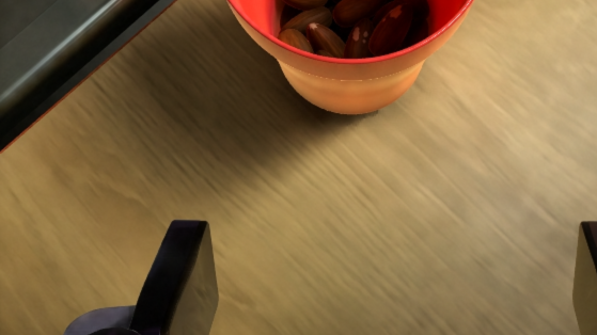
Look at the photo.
> Shift needed to aim at the red cup at pixel (x=366, y=82), excluding any forward motion? Answer in a sentence.
Move 0.009 metres left and 0.008 metres up.
> is point (x=453, y=322) left of the jaws
Reply YES or NO.
NO.
> what move, relative to the hand itself, reaches the almond at pixel (x=377, y=45)
Answer in a sentence.
I'd say 0.008 metres left, 0.000 metres up and 0.120 metres forward.
> sideways move needed to align with point (x=456, y=196)? Tell me briefly.
0.020 metres right to line up with point (x=456, y=196).
